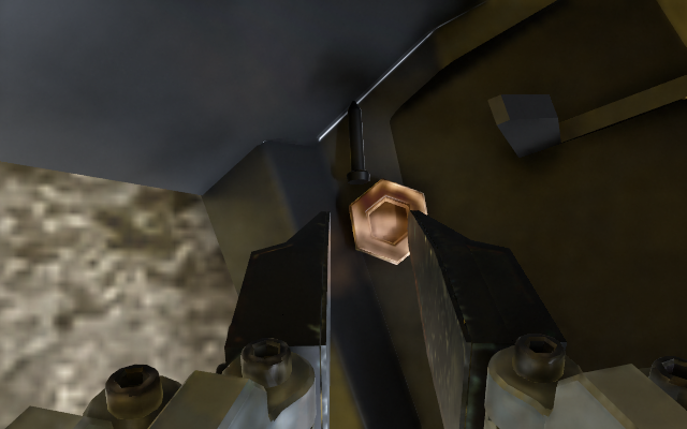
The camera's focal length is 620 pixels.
From the viewpoint of this photo, the long black screw @ (354, 135) is 19.6 cm away.
The z-distance from the camera to point (408, 276) is 19.6 cm.
In camera coordinates, point (78, 213) has a depth of 19.3 cm.
The estimated depth of point (559, 310) from the camera is 18.7 cm.
Seen from the camera, point (99, 247) lies at a depth of 19.5 cm.
